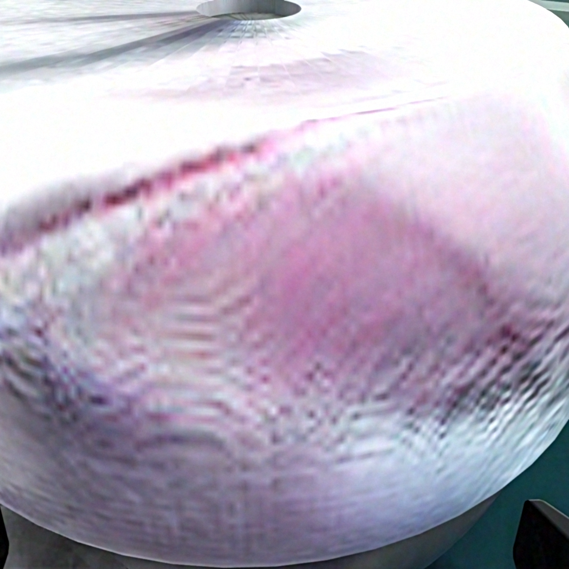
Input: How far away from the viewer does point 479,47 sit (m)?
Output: 0.061 m
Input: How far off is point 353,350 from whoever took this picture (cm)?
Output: 4.6 cm
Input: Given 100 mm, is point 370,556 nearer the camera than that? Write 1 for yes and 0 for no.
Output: 1
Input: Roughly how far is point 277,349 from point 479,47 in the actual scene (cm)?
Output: 4.1 cm
